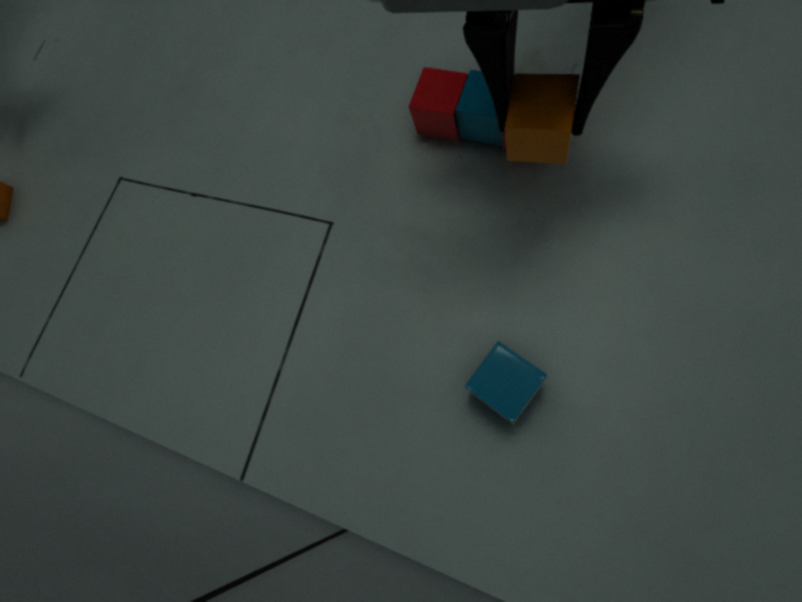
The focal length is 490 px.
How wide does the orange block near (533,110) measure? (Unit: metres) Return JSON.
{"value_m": 0.040}
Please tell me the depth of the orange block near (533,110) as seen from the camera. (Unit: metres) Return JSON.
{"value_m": 0.303}
